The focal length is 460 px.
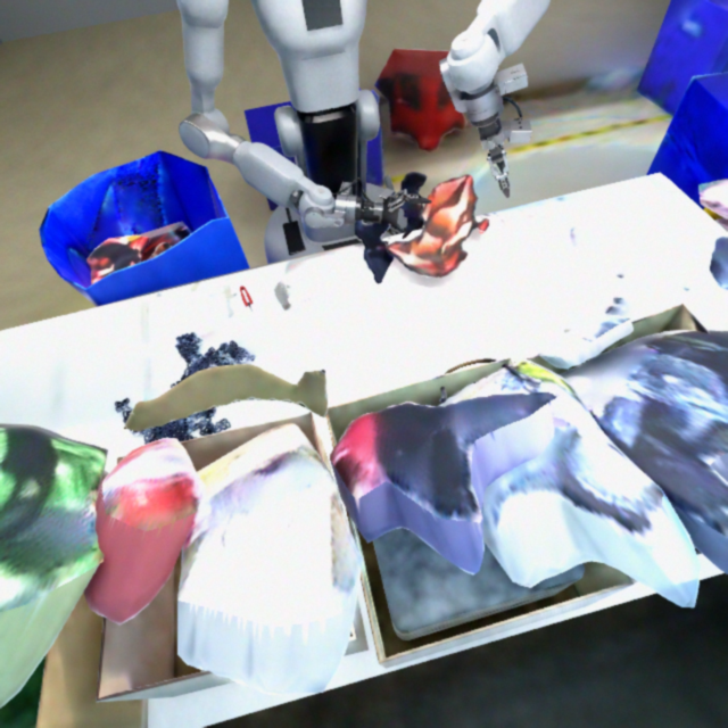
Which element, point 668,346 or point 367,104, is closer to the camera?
point 668,346

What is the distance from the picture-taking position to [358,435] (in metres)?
0.659

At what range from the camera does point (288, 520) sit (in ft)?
1.745

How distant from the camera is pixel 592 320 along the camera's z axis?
30.86 inches

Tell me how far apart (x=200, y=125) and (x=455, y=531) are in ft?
3.737

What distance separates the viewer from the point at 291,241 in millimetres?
1638

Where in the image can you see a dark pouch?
[412, 476]

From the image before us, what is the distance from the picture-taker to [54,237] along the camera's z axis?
135.6 centimetres

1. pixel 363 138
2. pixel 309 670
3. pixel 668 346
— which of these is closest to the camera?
pixel 309 670

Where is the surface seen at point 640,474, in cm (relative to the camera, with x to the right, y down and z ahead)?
(33.0, 13.2, 54.8)

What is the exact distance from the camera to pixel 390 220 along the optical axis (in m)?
1.213

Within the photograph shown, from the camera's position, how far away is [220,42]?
3.420 ft

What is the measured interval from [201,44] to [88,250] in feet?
2.679

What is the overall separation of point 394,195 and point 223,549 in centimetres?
95.7

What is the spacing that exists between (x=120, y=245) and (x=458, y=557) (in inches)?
56.17

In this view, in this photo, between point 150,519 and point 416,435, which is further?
point 416,435

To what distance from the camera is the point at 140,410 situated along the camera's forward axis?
66.0 centimetres

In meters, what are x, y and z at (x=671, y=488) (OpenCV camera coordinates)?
(0.361, 0.146, 0.540)
